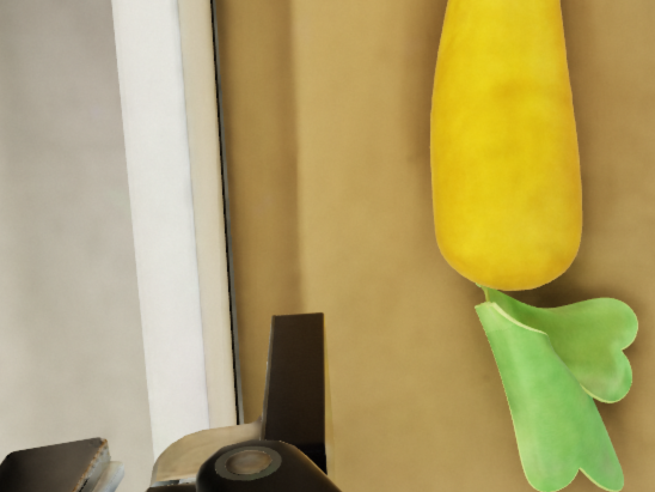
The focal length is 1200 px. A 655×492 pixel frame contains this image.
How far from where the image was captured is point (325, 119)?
30.1 cm

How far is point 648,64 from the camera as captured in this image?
1.006 feet

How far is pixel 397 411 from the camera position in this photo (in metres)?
0.330

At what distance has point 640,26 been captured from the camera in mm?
303

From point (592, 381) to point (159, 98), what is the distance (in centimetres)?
14.0

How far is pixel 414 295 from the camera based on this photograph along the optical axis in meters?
0.319

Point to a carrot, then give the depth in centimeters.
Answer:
(539,354), 28.6 centimeters

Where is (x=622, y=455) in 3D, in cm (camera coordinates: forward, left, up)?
(34.6, -8.6, -6.1)

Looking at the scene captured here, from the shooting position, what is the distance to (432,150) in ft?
0.931

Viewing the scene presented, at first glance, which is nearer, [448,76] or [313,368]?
[313,368]

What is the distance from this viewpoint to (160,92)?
227mm

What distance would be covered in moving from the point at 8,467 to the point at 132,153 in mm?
122

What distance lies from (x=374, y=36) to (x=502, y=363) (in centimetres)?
8.7

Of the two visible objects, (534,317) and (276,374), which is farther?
(534,317)

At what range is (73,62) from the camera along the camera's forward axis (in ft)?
2.583

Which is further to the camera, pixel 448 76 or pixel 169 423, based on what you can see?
pixel 448 76

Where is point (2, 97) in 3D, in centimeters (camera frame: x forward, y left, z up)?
(79.5, 21.3, 9.7)
